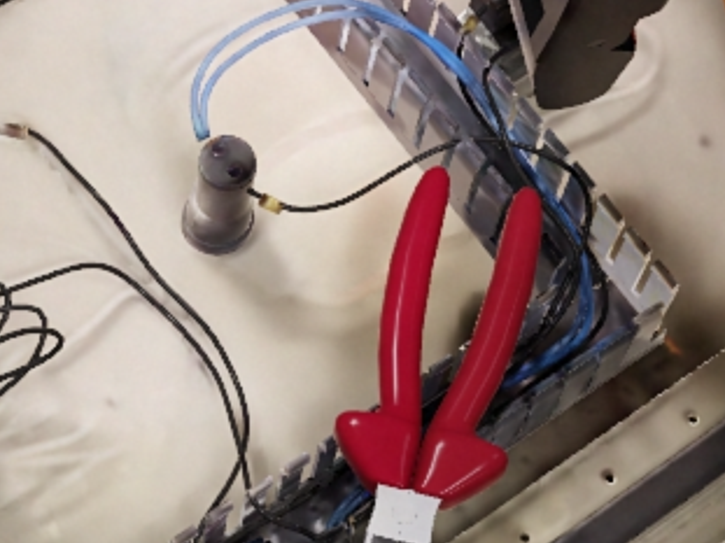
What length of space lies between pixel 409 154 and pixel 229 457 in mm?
132

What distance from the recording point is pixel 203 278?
1.026 meters

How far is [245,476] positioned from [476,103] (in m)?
0.177

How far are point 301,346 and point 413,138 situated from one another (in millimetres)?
86

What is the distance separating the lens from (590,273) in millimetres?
1041

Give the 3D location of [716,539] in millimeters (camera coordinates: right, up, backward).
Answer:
(122, -92, -1009)

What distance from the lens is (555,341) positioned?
1030mm

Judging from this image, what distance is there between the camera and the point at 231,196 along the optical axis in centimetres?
99.4

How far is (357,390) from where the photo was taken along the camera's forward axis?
40.02 inches

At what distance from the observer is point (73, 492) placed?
0.992 meters

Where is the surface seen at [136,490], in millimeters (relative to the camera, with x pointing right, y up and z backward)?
(-76, -74, -995)

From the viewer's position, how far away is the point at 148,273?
40.35 inches

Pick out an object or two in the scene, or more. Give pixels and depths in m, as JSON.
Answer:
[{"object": "red handled cutting pliers", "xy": [392, 436], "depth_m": 0.940}]

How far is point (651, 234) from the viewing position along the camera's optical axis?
1.051 metres
